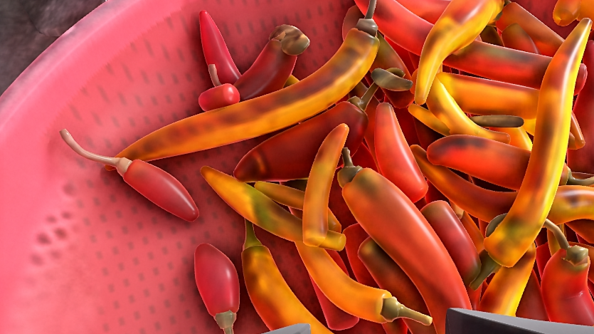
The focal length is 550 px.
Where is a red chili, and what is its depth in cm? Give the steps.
Position in the image: (209, 263)
Endpoints: (201, 296), (239, 286)
Size in pixels = √((239 − 201)² + (296 − 286)²) = 39 px
Real size ≈ 1.4 cm
Distance = focal length × real size / size in pixels = 550 × 1.4 / 39 = 19.7 cm
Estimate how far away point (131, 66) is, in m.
0.22
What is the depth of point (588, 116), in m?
0.23
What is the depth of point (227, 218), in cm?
22.3
